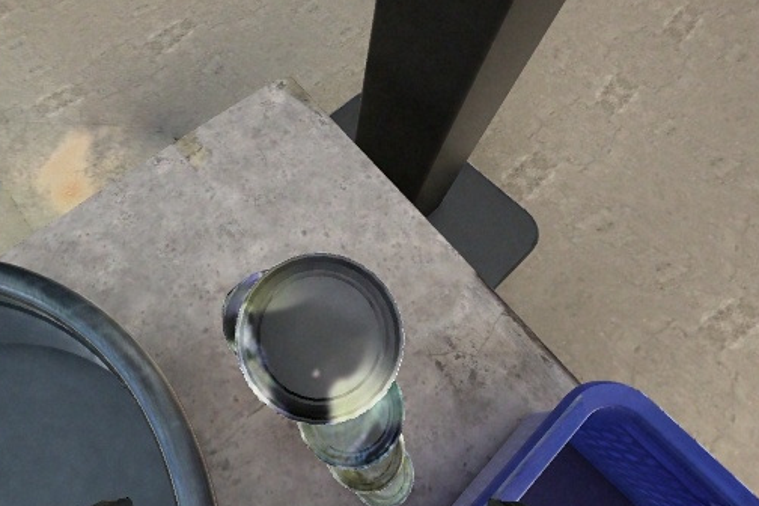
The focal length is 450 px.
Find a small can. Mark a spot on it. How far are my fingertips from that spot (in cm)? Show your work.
Where the fingertips would meet: at (310, 473), depth ~ 9.7 cm
Small can: at (295, 313), depth ~ 14.0 cm
Forward = object depth - fingertip depth = 14.0 - 9.7 = 4.3 cm
Right of the fingertips ~ -0.5 cm
Down from the fingertips ~ -2.6 cm
Straight-line distance = sqrt(forward**2 + right**2 + down**2) = sqrt(4.3**2 + (-0.5)**2 + (-2.6)**2) = 5.0 cm
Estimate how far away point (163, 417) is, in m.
0.308
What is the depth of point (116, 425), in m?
0.438
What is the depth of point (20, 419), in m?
0.439
